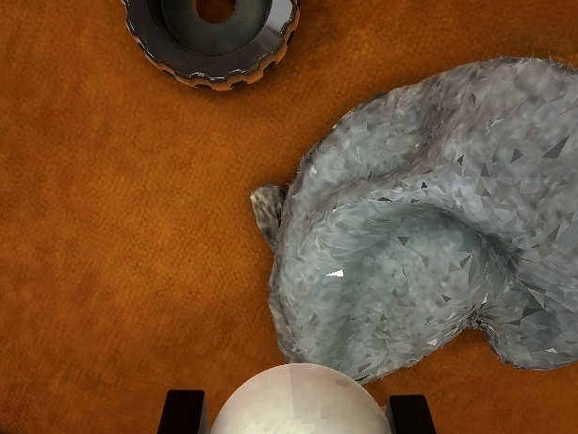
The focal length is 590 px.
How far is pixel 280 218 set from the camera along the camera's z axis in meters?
0.21

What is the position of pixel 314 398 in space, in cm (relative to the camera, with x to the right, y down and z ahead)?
(0.5, 3.2, 10.5)

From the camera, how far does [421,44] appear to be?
225mm

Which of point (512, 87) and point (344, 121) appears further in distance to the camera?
point (344, 121)

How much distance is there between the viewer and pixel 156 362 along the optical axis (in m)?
0.25

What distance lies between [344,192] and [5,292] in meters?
0.15

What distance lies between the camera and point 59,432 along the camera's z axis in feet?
0.83

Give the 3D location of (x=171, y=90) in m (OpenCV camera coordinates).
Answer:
(-0.046, -0.049, 0.226)

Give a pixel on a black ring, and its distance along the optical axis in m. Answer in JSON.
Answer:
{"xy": [238, 45], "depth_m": 0.210}

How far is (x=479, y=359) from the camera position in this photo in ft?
0.82

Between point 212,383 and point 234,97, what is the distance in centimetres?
12.0

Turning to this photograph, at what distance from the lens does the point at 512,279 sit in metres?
0.17

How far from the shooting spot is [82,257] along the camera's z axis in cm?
23.8

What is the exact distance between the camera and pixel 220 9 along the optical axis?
221 millimetres

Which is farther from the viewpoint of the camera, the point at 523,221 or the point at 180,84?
the point at 180,84

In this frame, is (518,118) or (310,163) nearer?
(518,118)

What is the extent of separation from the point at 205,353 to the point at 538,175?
0.15 meters

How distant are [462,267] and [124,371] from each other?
15.0 centimetres
